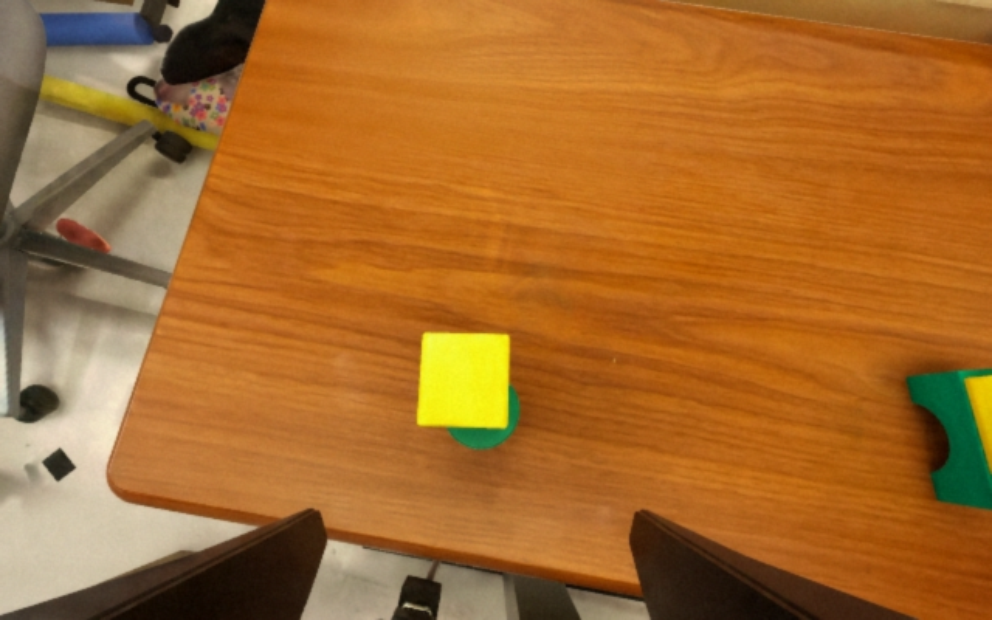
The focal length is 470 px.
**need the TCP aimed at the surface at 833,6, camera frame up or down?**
up

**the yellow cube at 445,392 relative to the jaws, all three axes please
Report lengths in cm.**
1.2 left, 0.3 up, 4.5 forward

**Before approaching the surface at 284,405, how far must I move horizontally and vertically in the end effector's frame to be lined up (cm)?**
10.3 left, 6.0 down

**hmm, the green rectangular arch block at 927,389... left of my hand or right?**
right

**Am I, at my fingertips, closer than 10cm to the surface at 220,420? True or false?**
False.

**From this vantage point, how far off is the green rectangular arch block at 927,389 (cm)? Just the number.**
22.8

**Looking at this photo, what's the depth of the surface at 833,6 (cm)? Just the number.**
32.3

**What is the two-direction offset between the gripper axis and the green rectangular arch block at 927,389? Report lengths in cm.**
21.4 right, 4.7 down

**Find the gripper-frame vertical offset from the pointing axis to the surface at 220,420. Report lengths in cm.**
6.6 down

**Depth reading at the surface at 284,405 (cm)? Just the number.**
23.7

